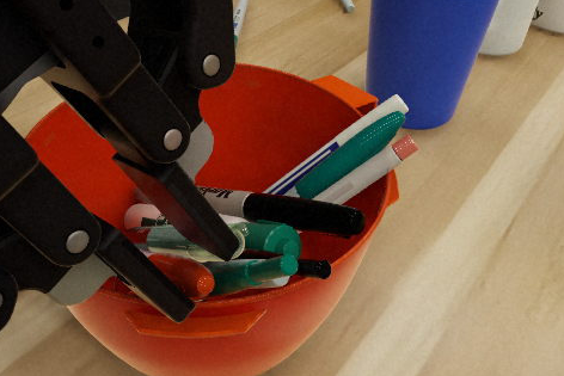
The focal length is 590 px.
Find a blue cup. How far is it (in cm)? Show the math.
Location: (431, 47)
Edges: (369, 15), (476, 57)
Apparent span = √((476 - 369)² + (57 - 15)²) = 115 px
Real span ≈ 6.9 cm
Depth = focal length · real span / apparent span = 590 · 6.9 / 115 = 35.4 cm
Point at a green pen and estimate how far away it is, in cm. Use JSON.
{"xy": [286, 265], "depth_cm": 14.2}
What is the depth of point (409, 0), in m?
0.321
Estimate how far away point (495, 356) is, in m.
0.252
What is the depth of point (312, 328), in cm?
21.2
